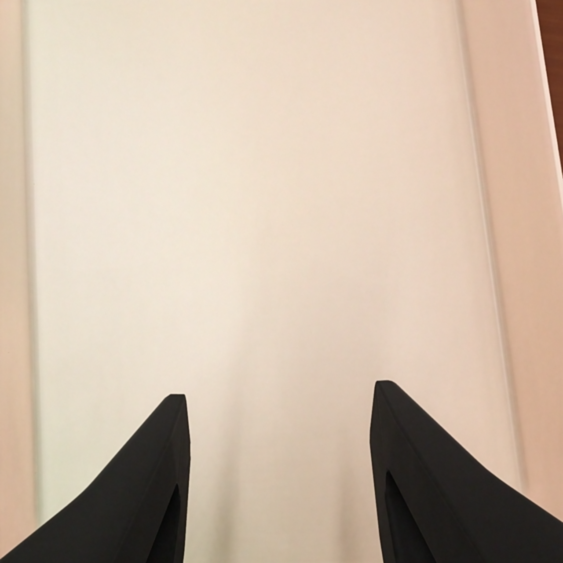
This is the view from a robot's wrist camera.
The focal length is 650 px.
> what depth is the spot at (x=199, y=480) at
~8.4 in
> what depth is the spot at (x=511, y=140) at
~8.8 in
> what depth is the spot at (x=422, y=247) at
~9.3 in
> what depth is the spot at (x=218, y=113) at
~9.2 in
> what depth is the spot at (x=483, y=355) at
~9.1 in
